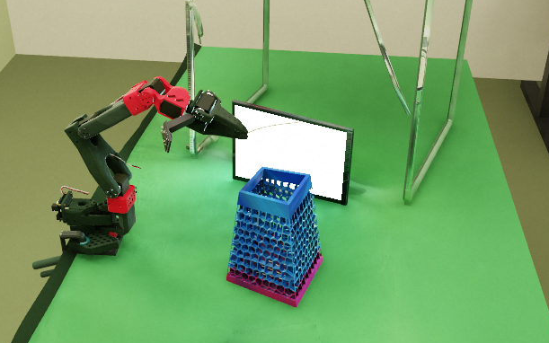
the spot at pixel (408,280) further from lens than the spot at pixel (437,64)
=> no
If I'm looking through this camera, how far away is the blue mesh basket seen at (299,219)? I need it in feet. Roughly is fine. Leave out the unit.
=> 4
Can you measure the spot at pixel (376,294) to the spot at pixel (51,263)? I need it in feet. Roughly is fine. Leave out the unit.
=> 2
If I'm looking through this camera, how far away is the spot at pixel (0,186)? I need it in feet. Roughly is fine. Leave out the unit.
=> 9
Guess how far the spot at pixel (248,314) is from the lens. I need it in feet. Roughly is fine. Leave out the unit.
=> 4
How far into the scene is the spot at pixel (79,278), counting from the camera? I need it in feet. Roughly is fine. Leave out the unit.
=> 4
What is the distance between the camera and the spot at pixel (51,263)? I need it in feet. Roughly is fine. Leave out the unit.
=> 5
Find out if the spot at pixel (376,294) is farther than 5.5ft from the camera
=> no
